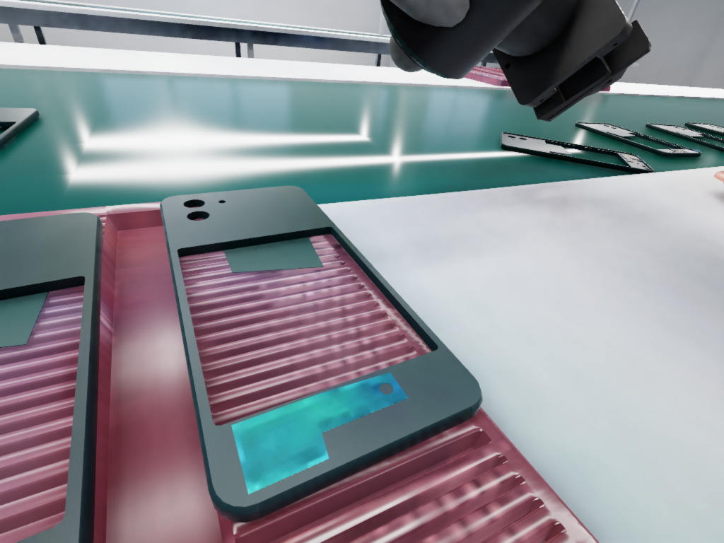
The surface at (610, 405) sits thirteen centimetres from the camera.
Out of the surface at (612, 234) and the surface at (410, 36), closest to the camera is the surface at (410, 36).
The range from the camera to the surface at (22, 416) is nine centimetres.
In camera coordinates, the surface at (312, 132) has a depth of forty-two centimetres.
The surface at (530, 220) and the surface at (22, 416) sit about twenty-seven centimetres from each other.
